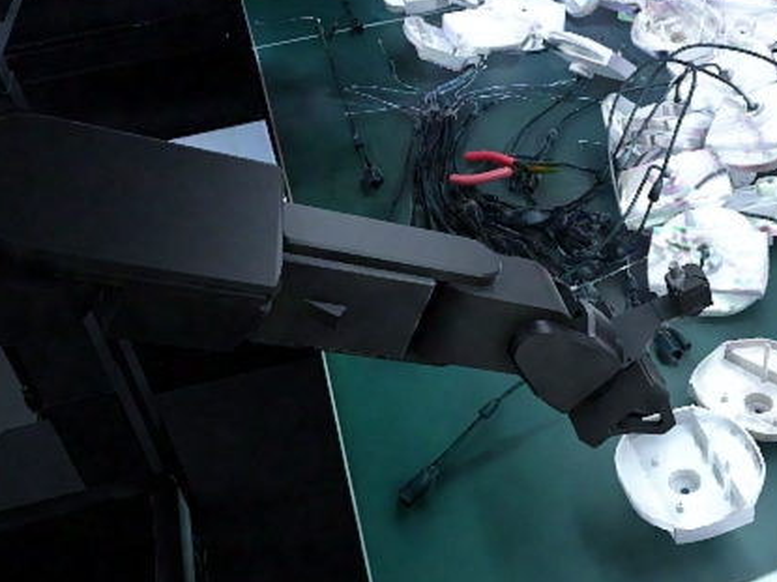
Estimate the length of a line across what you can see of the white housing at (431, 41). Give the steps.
Physical size ≈ 10.5 cm
Opposite edges: (402, 29), (478, 61)
Apparent size = √((478 − 402)² + (61 − 29)²) = 82 px
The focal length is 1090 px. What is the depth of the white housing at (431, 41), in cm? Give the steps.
Distance from the camera = focal length × physical size / apparent size = 1090 × 10.5 / 82 = 139.6 cm
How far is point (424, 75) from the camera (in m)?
1.407
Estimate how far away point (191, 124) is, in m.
2.283
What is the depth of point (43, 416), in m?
1.840
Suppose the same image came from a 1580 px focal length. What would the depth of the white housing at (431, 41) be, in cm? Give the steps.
Distance from the camera = focal length × physical size / apparent size = 1580 × 10.5 / 82 = 202.3 cm
